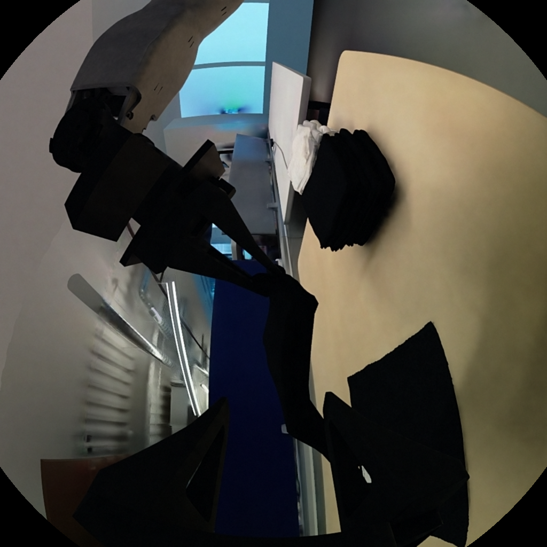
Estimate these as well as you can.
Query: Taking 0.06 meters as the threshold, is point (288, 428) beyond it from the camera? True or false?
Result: true
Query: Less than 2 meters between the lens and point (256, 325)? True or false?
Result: true
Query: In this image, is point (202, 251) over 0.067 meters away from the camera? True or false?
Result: true
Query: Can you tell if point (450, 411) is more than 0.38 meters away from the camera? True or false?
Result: false
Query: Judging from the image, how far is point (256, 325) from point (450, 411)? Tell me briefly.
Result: That's roughly 0.823 meters.
